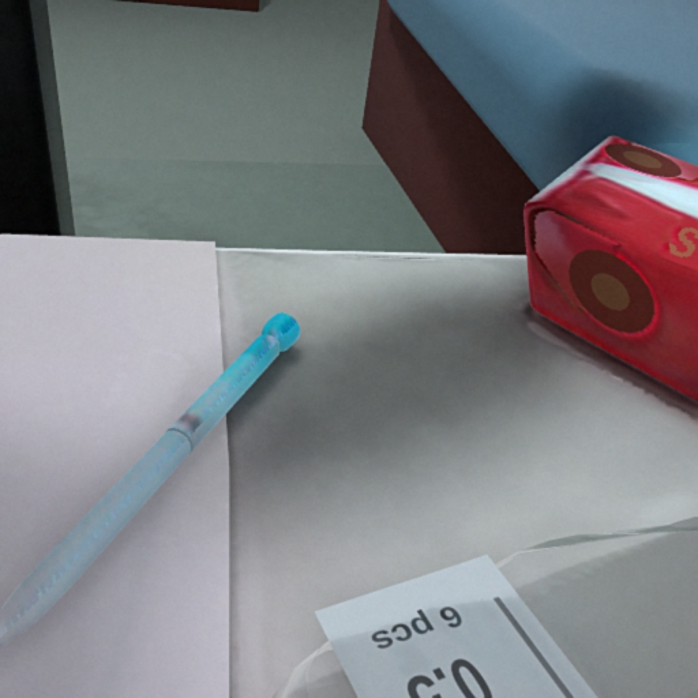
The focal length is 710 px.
How far is it from the light blue pen at x=104, y=518 over to the surface at x=411, y=180? 135.5 cm
Give me the direct distance from the surface at x=434, y=74 to the surface at x=634, y=201. 112.9 cm
Would the surface at x=633, y=297 be farther from the viewpoint than the light blue pen at x=104, y=518? yes
From where the camera stands, is the surface at x=670, y=330 or the surface at x=411, y=180 closer? the surface at x=670, y=330
does the camera sit more than 40 cm from the surface at x=634, y=201 no
Estimate depth: the surface at x=434, y=74. 133.4 cm
